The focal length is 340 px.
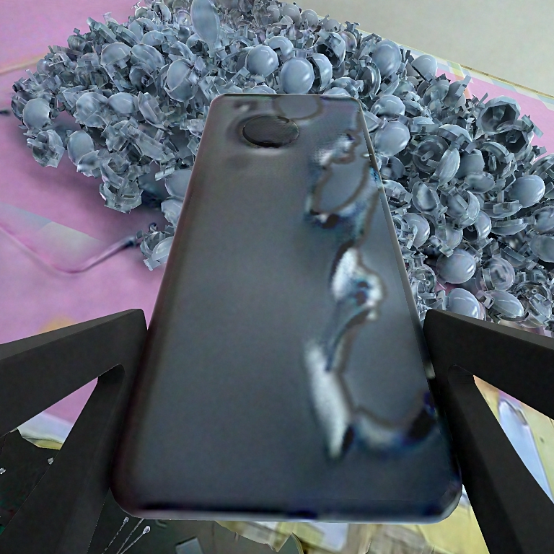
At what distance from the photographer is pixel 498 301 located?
213 mm

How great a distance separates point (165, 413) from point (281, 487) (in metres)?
0.028

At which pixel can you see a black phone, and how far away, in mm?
(274,337), 82 mm

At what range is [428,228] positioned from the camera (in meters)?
0.217

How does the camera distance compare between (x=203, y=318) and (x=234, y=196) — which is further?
(x=234, y=196)

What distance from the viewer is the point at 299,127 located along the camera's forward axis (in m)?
0.140

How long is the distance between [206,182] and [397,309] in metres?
0.076

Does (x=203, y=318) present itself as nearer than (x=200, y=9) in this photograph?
Yes

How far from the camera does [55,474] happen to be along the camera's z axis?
61 millimetres

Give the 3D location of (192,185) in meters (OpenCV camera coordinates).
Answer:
(-0.029, -0.032, 0.117)

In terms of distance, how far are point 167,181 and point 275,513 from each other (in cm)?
19.3

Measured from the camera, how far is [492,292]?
220mm

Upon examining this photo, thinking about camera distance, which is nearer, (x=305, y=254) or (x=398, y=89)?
(x=305, y=254)

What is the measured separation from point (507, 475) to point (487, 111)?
247mm

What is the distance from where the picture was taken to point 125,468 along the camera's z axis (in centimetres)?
6.5

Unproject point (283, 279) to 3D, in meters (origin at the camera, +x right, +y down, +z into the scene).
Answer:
(0.002, 0.001, 0.092)

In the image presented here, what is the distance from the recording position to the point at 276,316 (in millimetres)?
85

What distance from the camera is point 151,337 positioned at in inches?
3.22
